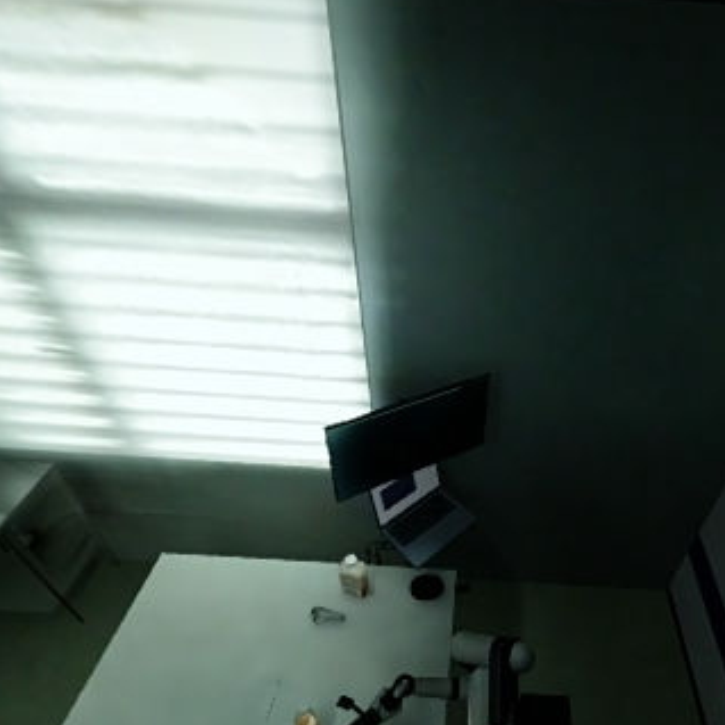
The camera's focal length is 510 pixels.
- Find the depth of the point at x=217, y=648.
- About 1.85 meters.
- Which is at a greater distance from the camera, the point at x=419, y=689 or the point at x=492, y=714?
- The point at x=419, y=689.
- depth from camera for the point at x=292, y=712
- About 1.62 meters.
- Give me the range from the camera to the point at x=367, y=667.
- About 1.70 meters.
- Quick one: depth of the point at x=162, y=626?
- About 1.97 meters.
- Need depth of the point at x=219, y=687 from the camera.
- About 1.73 meters.
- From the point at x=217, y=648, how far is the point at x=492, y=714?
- About 1.21 meters.
